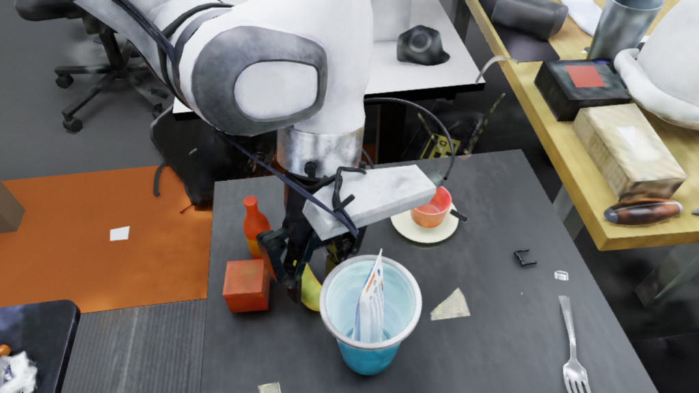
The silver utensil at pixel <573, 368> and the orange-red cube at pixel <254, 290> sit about 37.3 centimetres from each other.
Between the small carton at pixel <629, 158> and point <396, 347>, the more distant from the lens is the small carton at pixel <629, 158>.
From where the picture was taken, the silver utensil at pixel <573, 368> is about 51.5 centimetres away.
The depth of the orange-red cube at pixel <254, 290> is 53.2 centimetres.
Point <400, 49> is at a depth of 105.6 centimetres.
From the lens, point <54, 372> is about 50.5 centimetres away.
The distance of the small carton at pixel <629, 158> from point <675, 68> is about 16.9 centimetres.
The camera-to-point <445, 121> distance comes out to 185.8 centimetres.
